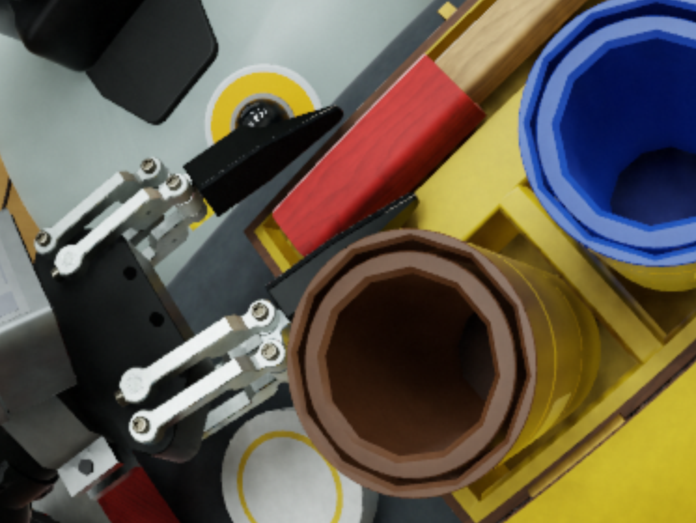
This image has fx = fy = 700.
Is the spot at [280, 307] nearer to the camera than the brown container @ [547, 312], or the other way round? Answer: The brown container @ [547, 312].
Compute the norm of the vector from the spot at [125, 475] to the brown container @ [547, 312]. Answer: 15.1 cm.
Depth reading at the spot at [23, 141]? Answer: 67.1 cm.
Where along the depth axis is the spot at [678, 77], counting from the camera? Answer: 16.2 cm.
In terms of distance from the camera, does the spot at [445, 482] exceed the spot at [125, 475]? Answer: No.
The spot at [84, 480] or the spot at [413, 279]: which one is nearer the camera? Answer: The spot at [413, 279].
Straight-line distance, the spot at [280, 307] to the spot at [445, 482]? Answer: 8.5 cm.
Tell me how far it is between the spot at [23, 141] and the spot at [413, 279]. Answer: 62.3 cm.
